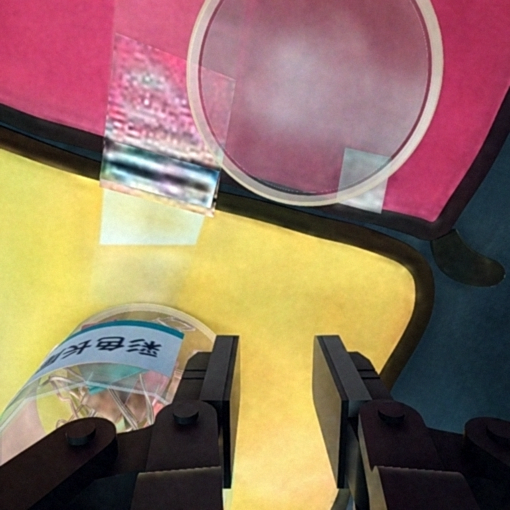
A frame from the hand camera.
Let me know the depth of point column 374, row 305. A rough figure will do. 21 centimeters
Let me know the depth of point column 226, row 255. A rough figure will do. 20 centimeters
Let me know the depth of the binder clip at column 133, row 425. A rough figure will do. 19 centimeters
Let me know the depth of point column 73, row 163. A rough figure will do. 19 centimeters
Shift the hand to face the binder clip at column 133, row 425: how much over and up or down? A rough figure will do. left by 6 centimeters, down by 6 centimeters
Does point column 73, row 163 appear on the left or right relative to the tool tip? left
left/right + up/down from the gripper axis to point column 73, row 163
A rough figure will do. left by 9 centimeters, up by 6 centimeters
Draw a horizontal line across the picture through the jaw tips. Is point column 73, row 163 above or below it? above
